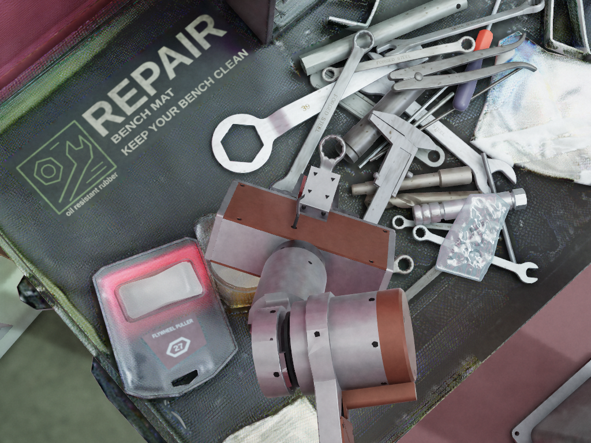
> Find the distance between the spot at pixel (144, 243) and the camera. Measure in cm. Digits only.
101.4
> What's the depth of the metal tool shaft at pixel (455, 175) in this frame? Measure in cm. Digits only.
102.4
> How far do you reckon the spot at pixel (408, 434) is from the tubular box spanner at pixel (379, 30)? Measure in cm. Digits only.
65.6
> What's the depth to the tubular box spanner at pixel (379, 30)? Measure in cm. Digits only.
103.8
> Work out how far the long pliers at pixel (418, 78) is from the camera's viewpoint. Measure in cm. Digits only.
100.9
